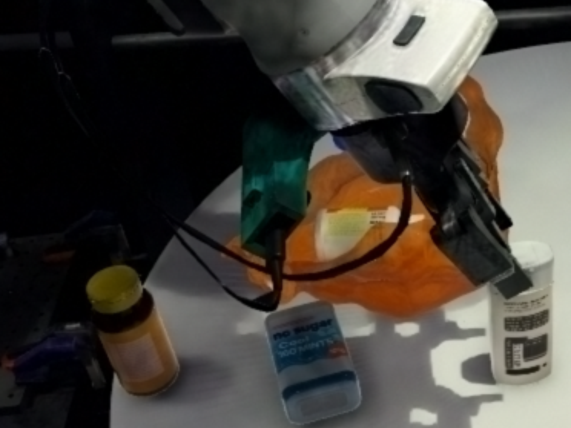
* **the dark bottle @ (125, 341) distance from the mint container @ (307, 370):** 143 mm
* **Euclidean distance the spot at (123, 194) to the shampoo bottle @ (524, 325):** 726 mm
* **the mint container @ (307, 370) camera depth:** 653 mm
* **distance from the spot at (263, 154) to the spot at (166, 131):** 1495 mm
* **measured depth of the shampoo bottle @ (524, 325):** 616 mm
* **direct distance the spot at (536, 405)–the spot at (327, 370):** 158 mm
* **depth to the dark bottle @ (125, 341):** 678 mm
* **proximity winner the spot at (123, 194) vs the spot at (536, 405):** the spot at (536, 405)
